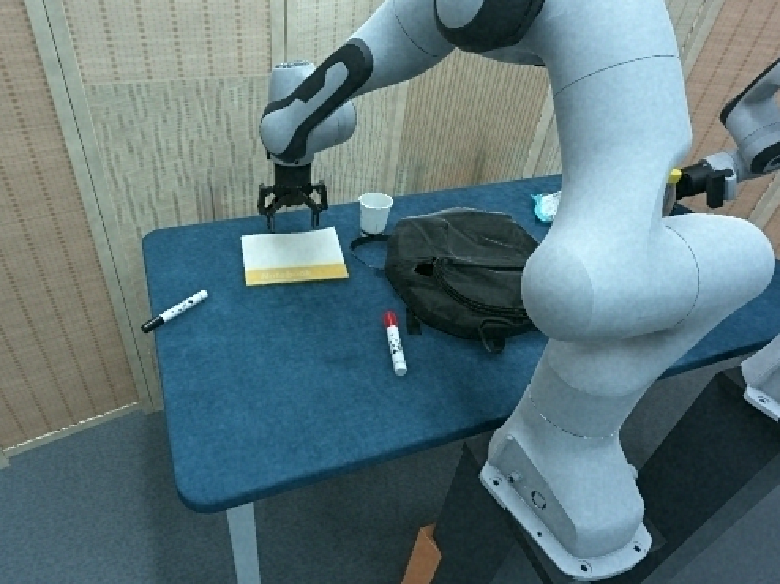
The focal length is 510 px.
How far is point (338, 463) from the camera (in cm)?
71.9
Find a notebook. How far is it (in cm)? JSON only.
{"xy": [273, 265], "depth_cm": 105.9}
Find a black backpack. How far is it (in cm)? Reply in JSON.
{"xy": [468, 251], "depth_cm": 104.9}
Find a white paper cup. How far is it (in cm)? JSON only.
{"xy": [375, 223], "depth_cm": 113.9}
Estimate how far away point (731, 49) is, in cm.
147.5
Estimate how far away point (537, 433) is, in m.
0.619
